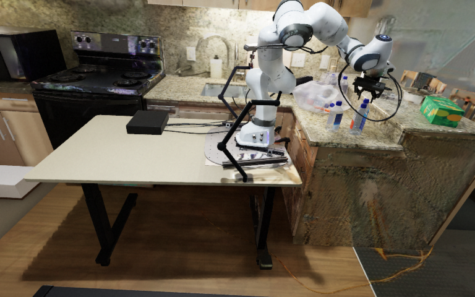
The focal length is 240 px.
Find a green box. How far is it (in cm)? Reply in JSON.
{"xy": [430, 106], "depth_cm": 134.8}
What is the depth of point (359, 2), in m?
1.696
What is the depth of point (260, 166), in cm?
120.3
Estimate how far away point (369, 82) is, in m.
1.126
